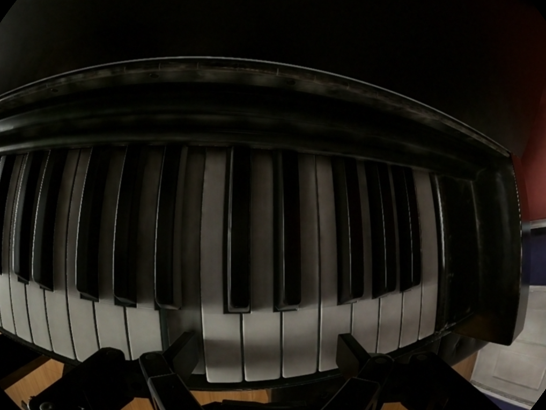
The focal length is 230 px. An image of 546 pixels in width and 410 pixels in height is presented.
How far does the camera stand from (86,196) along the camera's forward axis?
4.01 inches

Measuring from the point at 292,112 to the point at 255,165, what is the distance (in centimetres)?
4.4

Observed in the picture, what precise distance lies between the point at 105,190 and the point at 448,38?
8.04 inches

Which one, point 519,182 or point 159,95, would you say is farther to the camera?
point 519,182

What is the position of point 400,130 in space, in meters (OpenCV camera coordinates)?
(0.080, -0.047, 0.121)

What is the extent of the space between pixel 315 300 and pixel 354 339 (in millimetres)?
35

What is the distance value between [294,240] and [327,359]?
8.6 centimetres

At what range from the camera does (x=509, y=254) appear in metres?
0.124

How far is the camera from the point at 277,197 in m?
0.135

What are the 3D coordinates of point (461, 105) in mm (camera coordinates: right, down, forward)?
(99, -52, 82)

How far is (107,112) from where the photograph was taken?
0.087 meters

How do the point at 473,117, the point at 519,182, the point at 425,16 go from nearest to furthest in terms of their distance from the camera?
the point at 425,16, the point at 473,117, the point at 519,182

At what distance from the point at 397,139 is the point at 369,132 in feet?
0.071

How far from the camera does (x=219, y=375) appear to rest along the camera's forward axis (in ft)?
0.352

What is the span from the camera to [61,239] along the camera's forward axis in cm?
10.1

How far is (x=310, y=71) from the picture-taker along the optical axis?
0.282ft

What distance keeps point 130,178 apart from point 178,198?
32 millimetres

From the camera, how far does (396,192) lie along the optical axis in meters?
0.158

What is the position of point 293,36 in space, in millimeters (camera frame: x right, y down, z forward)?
(7, -57, 62)

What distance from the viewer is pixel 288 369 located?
0.381ft

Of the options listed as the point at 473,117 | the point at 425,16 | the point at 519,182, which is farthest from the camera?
the point at 519,182

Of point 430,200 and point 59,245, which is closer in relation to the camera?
point 59,245
